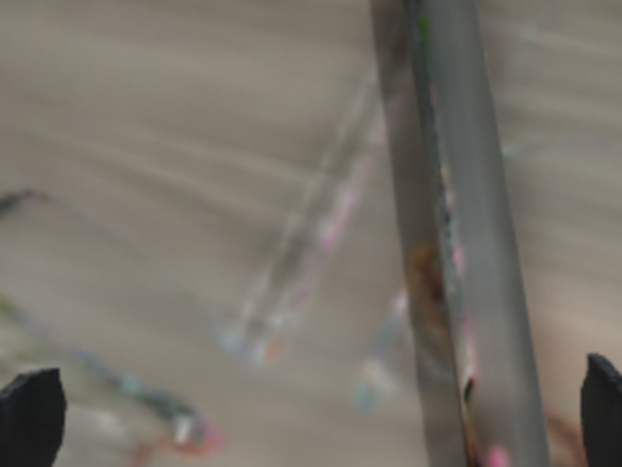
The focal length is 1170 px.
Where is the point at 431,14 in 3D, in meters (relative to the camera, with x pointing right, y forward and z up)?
(0.038, 0.370, 0.068)

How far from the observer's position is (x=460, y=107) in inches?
14.00

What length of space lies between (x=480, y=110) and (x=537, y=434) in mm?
101

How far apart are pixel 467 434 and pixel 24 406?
0.23 m

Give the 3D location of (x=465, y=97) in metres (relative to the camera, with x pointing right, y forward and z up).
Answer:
(0.047, 0.357, 0.041)

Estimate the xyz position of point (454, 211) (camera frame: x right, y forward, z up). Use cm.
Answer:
(4.2, 34.4, 0.6)

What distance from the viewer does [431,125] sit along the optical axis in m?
0.36

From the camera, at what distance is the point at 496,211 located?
0.34m

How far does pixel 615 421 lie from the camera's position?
0.10 metres

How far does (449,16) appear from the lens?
369mm

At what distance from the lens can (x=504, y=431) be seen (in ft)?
1.03

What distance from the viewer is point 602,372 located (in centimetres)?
10.6

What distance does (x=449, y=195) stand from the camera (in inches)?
13.65

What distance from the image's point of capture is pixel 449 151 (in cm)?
35.1
